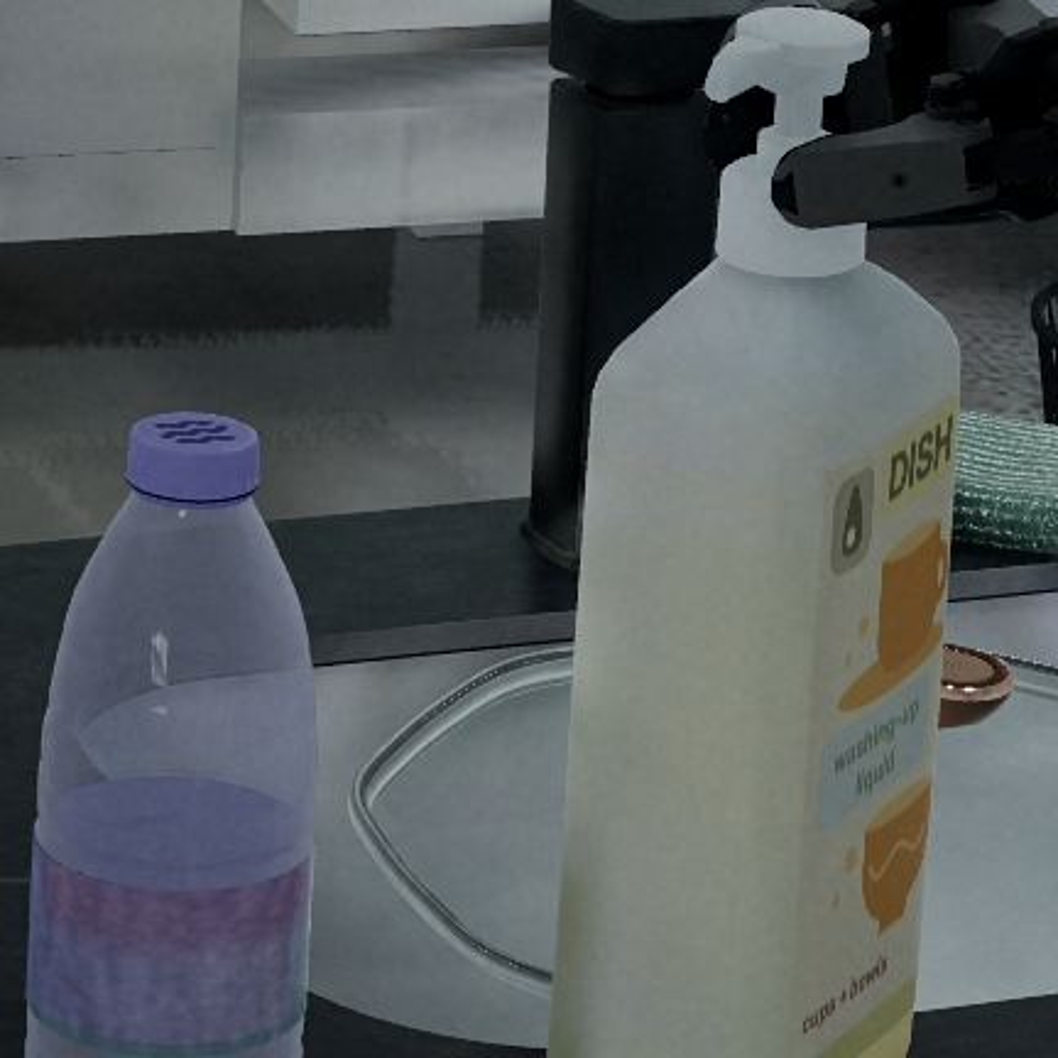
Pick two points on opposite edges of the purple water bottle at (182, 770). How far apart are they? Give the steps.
Real size ≈ 7.1 cm
Edges: (39, 763), (317, 778)
Apparent size = √((317 − 39)² + (778 − 763)²) = 278 px
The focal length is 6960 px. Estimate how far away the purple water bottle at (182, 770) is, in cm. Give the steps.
Distance from the camera = focal length × real size / apparent size = 6960 × 7.1 / 278 = 177.8 cm
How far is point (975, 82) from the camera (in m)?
1.759
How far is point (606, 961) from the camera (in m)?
1.816
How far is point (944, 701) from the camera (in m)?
2.051
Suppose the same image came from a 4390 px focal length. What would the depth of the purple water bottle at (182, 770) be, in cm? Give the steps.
Distance from the camera = focal length × real size / apparent size = 4390 × 7.1 / 278 = 112.1 cm
